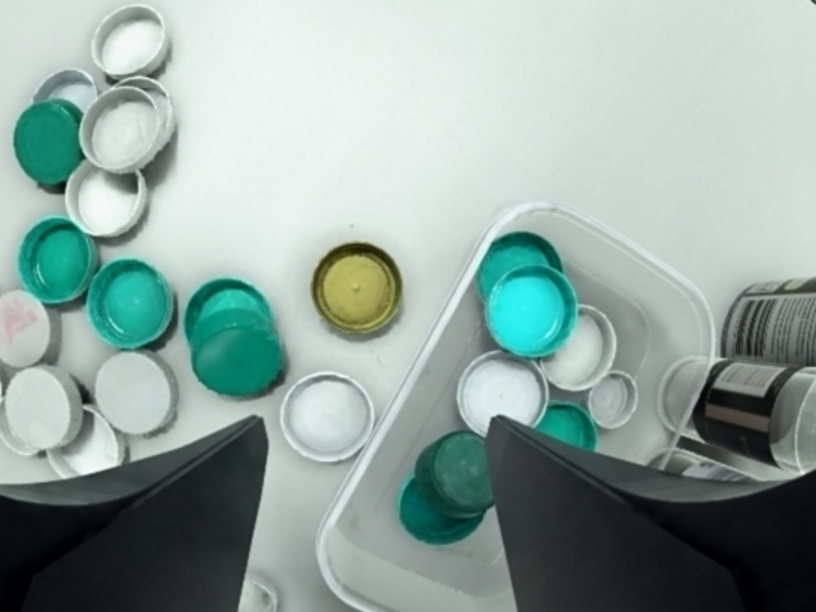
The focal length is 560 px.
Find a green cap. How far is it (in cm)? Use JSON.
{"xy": [237, 350], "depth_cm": 22.4}
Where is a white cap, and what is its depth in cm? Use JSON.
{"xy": [140, 27], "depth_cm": 25.7}
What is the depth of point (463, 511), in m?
0.21
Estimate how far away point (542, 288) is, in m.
0.24
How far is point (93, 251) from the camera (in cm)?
24.0
